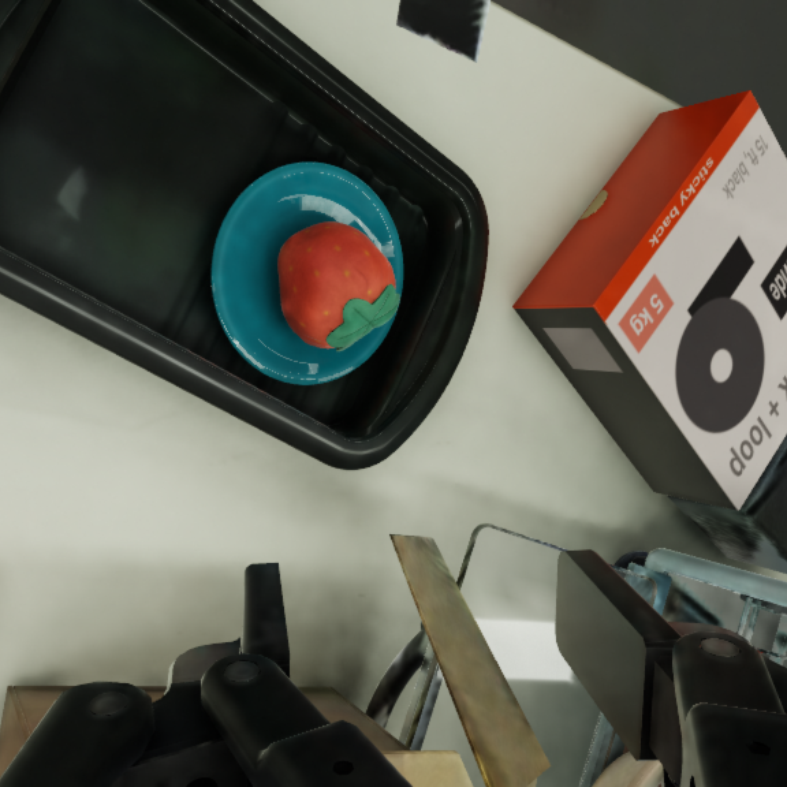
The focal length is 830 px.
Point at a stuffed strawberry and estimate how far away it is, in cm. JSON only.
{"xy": [324, 293], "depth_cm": 34.2}
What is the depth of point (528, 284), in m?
0.45
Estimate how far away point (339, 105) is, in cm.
35.7
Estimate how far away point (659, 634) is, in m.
0.13
